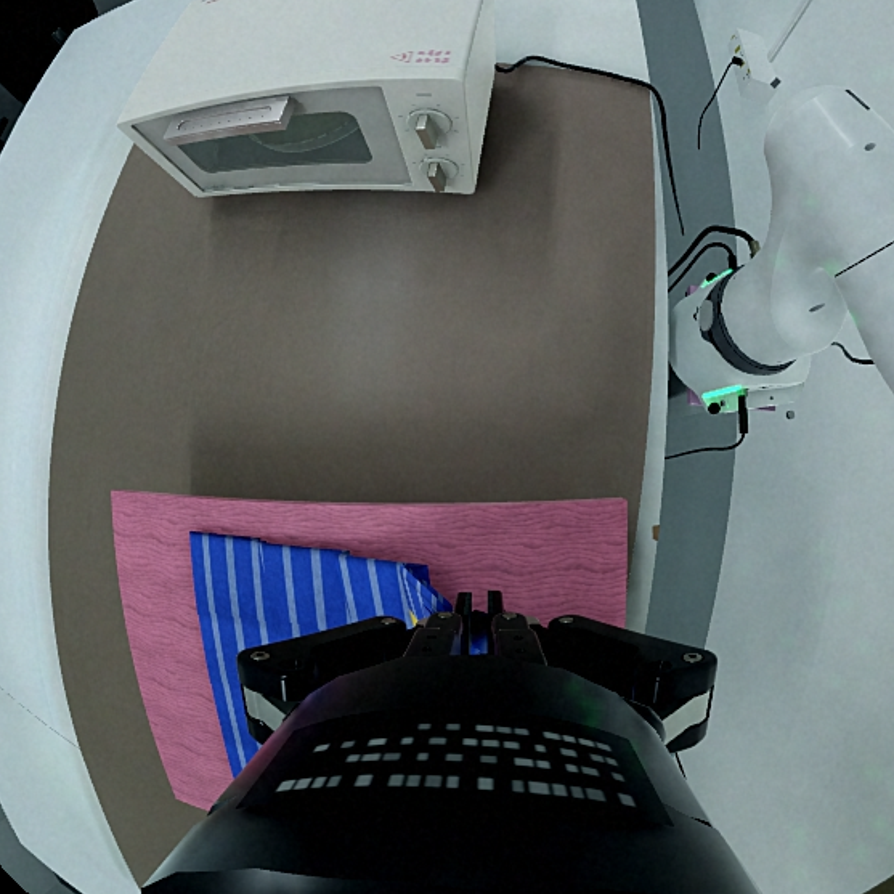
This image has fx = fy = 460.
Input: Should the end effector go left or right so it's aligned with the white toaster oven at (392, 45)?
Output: Left
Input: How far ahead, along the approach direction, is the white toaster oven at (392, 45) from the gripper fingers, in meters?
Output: About 0.056 meters
